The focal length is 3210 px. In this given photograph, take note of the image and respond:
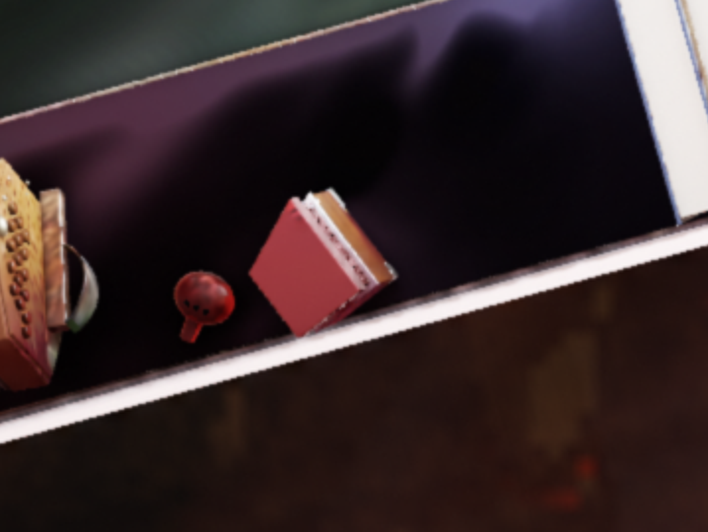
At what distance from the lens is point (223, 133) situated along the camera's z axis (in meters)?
2.62

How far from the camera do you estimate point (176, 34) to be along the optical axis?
8.594 ft

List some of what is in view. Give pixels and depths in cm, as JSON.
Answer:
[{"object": "red ocarina", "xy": [196, 302], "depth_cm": 259.4}, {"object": "red box", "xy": [304, 259], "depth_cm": 244.9}]

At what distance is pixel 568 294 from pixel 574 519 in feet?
0.90

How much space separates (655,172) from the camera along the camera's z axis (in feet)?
8.37

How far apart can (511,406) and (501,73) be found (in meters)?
1.37

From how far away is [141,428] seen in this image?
399.7cm

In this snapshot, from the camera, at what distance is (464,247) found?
2585 mm

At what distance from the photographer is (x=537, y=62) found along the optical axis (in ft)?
8.41

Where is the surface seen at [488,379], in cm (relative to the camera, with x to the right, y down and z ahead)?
(16.3, 13.8, 390.7)

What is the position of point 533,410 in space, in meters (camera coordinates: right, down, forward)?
(0.218, 0.176, 3.897)

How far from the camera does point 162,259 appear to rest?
2.63 meters

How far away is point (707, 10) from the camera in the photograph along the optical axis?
2248mm
